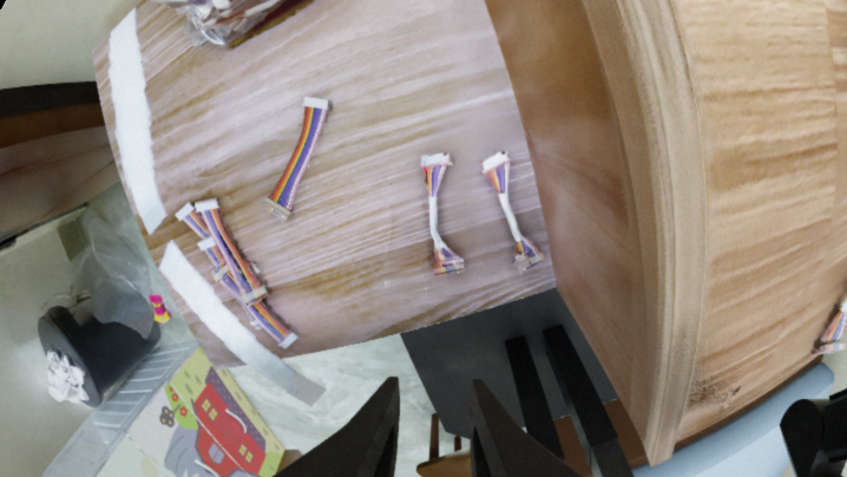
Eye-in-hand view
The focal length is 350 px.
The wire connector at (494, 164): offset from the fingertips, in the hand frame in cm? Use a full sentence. To touch the wire connector at (494, 164), the robot must shift its gripper 4 cm right, 4 cm up and 19 cm forward.
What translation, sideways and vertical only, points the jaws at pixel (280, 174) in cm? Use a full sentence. You point straight at pixel (280, 174) after moving 14 cm left and 4 cm up.
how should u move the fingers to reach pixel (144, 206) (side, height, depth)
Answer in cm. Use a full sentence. Getting the fingertips onto pixel (144, 206) requires moving 32 cm left, 2 cm up and 19 cm forward.
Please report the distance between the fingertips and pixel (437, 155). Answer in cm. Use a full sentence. The straight-line distance between the gripper tips and pixel (437, 155) is 19 cm.
